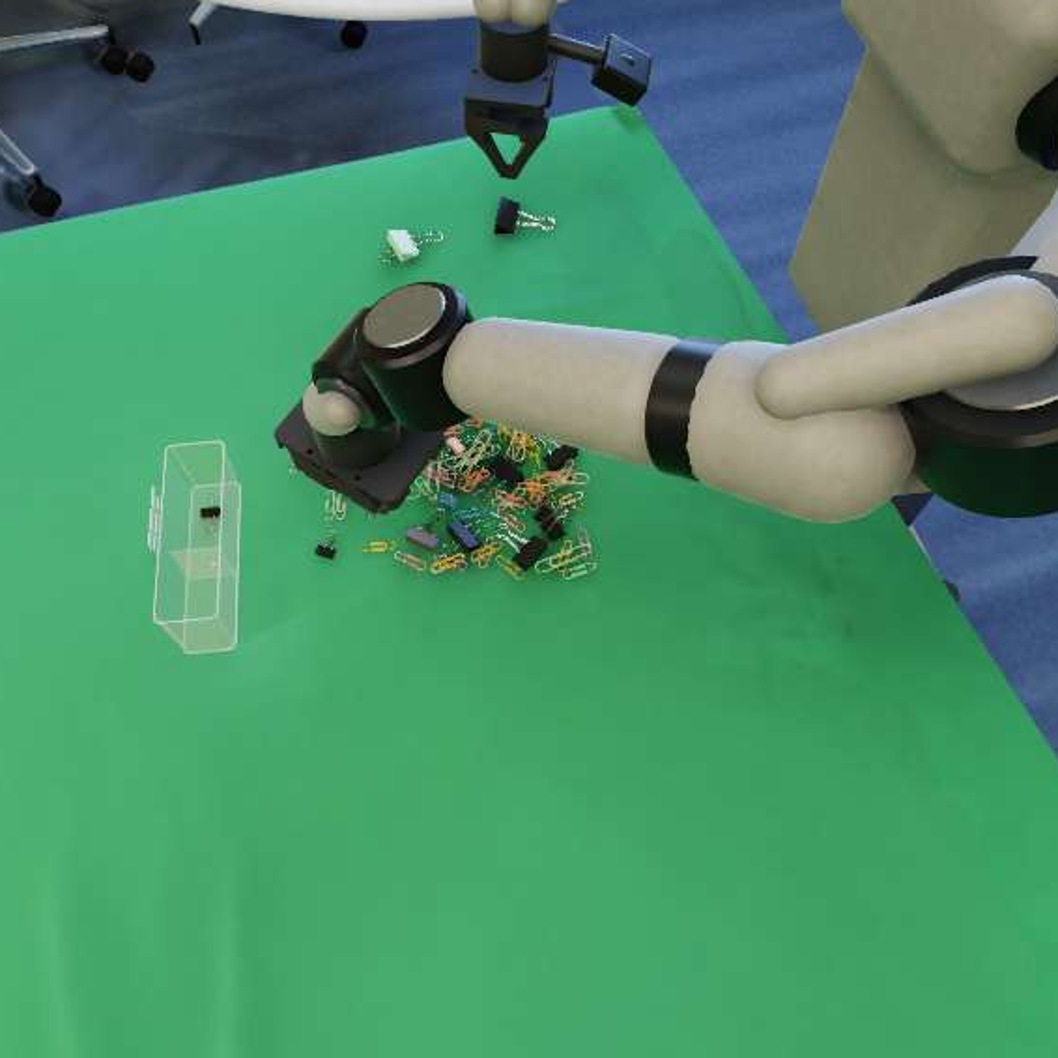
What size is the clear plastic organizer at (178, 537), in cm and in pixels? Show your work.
Real size ≈ 16.1 cm
Edge pixels: (190, 653), (196, 443)
Apparent size = √((196 − 190)² + (653 − 443)²) = 210 px
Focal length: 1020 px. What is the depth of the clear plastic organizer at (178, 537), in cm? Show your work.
Depth = focal length × real size / apparent size = 1020 × 16.1 / 210 = 78.2 cm
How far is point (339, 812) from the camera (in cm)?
71.4
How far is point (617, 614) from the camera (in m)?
0.79
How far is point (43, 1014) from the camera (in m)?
0.65
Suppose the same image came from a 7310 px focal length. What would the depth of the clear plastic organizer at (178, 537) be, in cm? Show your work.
Depth = focal length × real size / apparent size = 7310 × 16.1 / 210 = 560.4 cm
